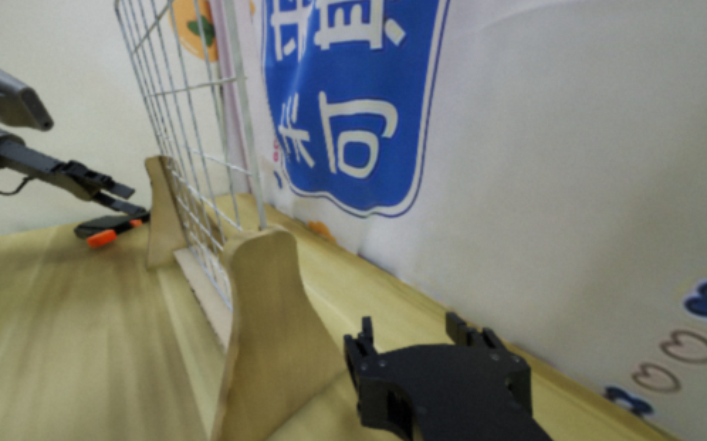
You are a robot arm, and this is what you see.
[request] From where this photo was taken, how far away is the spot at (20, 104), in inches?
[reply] Maybe 13.3 in.
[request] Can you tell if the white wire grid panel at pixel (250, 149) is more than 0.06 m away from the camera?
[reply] Yes
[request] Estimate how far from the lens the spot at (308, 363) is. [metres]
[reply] Roughly 0.197 m.
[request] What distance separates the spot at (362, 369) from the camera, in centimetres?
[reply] I'd say 11.2 cm.
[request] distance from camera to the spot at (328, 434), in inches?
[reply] It's roughly 7.6 in from the lens.
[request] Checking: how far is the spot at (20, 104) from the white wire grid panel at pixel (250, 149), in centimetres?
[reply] 50.7 cm
